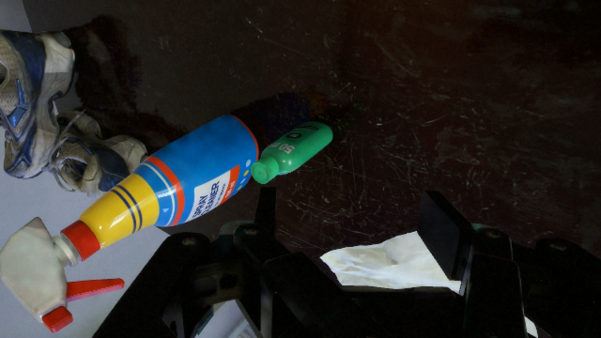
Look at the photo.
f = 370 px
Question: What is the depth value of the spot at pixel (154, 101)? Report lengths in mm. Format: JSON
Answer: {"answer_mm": 537}

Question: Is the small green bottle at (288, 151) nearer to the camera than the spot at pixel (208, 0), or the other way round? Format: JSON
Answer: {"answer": "small green bottle at (288, 151)"}

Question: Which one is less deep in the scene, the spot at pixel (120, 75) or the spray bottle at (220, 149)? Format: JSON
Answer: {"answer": "spray bottle at (220, 149)"}

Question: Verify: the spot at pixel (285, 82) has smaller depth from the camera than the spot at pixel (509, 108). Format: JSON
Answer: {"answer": false}

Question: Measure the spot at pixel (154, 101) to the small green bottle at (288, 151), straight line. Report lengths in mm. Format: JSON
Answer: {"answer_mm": 297}

